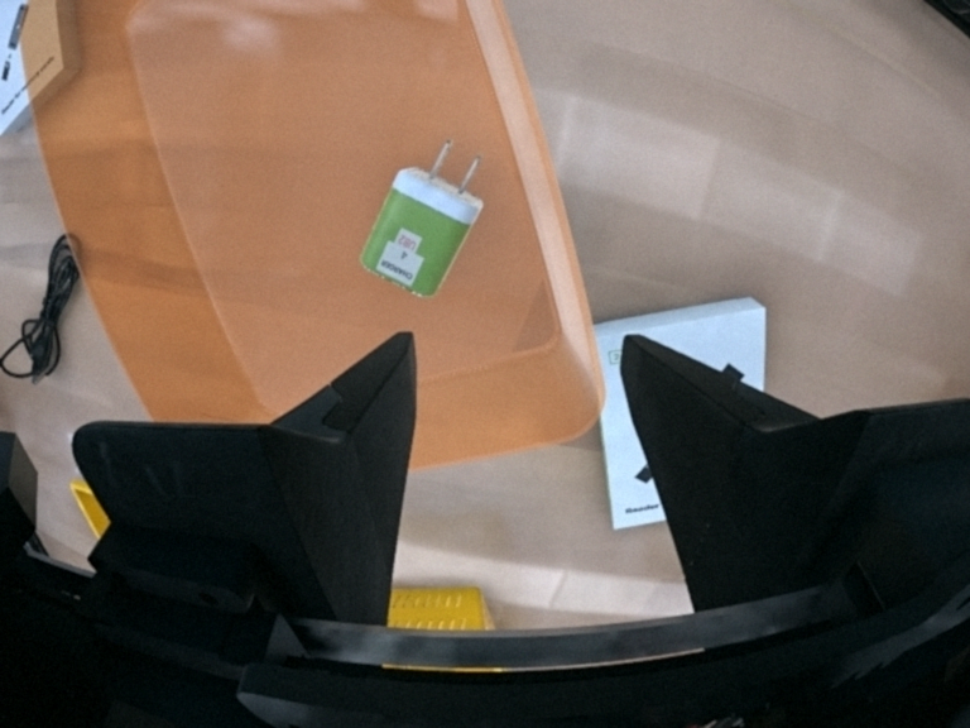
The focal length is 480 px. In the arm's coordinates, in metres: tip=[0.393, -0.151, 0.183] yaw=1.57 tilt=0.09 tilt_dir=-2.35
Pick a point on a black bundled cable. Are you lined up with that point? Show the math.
Black bundled cable: at (42, 349)
Where the gripper would land: (527, 263)
Gap right in the image ≈ -0.320 m
Gap up in the image ≈ -0.034 m
Image right, in the arm's axes = (cos(yaw), sin(yaw)) = (cos(1.57), sin(1.57)) = (0.001, 1.000)
Image up, in the arm's axes = (-sin(yaw), cos(yaw)) = (-1.000, 0.001)
Move = gap right × image right + gap up × image up = -0.320 × (0.001, 1.000) + (-0.034) × (-1.000, 0.001) = (0.034, -0.320) m
New position = tip + move = (0.393, -0.151) + (0.034, -0.320) = (0.427, -0.471) m
Distance to move = √(0.034² + (-0.320)²) = 0.322 m
Lined up (within 0.02 m)? 0.322 ≥ 0.02, so no
